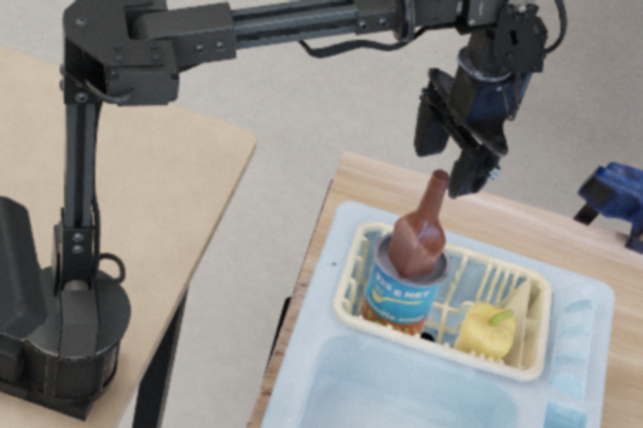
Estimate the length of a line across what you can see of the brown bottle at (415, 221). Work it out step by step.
Actual size ≈ 3.6 cm
Edge pixels: (399, 218), (442, 228)
Size in the image = √((442 - 399)² + (228 - 218)²) = 44 px
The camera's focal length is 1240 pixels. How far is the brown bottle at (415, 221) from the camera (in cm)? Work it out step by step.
Depth = focal length · actual size / size in the image = 1240 · 3.6 / 44 = 101.5 cm
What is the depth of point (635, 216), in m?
1.26
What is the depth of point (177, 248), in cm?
124.9
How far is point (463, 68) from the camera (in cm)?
89.9
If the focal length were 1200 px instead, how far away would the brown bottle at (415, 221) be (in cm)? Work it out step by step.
Depth = focal length · actual size / size in the image = 1200 · 3.6 / 44 = 98.2 cm
